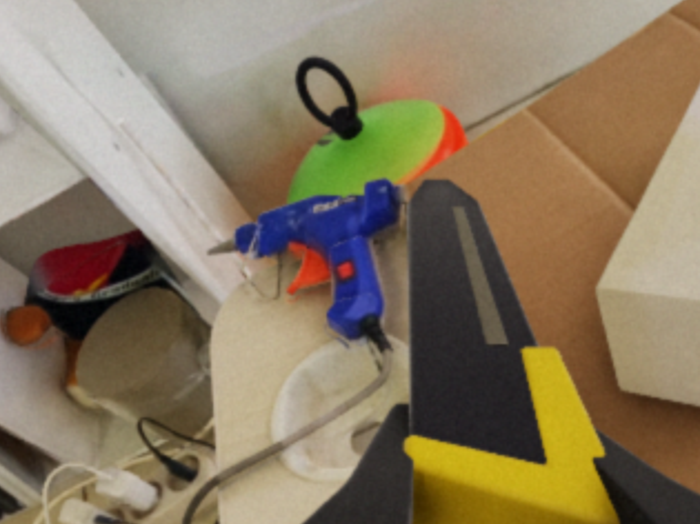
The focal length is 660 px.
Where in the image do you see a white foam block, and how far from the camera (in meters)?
(674, 280), 0.197 meters

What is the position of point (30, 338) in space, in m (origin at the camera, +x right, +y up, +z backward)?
(-0.318, -0.081, -0.677)

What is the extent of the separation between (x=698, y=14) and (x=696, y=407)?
23.3 cm

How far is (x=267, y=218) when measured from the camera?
1.298 feet

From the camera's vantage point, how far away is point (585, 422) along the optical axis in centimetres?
8.5

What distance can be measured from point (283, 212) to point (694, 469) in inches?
10.09

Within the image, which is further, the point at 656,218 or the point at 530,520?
the point at 656,218

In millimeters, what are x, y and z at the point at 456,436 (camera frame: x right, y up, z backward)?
(14, -23, -84)

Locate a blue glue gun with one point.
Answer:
[347, 243]

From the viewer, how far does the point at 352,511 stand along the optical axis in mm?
65

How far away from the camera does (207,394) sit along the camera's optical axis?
2.124 feet

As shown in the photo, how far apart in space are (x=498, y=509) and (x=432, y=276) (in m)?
0.06

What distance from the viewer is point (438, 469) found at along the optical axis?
0.256ft

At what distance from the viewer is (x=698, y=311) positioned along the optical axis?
0.629 feet

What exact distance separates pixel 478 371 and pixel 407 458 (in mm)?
23

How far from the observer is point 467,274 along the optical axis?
0.13 metres

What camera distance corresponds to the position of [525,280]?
1.028 feet
